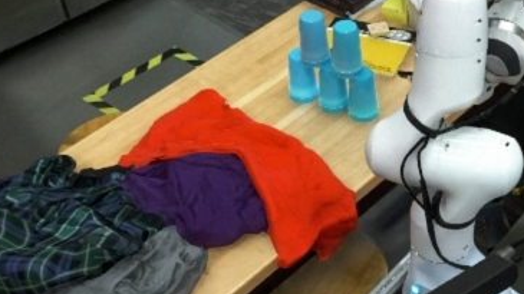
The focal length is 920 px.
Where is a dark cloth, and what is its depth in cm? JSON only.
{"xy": [81, 178], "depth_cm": 188.1}
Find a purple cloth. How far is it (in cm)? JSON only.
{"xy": [216, 207], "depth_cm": 181.9}
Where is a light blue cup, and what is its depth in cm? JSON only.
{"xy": [348, 40], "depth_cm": 198.2}
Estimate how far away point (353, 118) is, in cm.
211.2
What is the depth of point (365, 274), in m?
2.178
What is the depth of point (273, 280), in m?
1.881
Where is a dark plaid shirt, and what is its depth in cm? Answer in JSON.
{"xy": [91, 231], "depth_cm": 168.1}
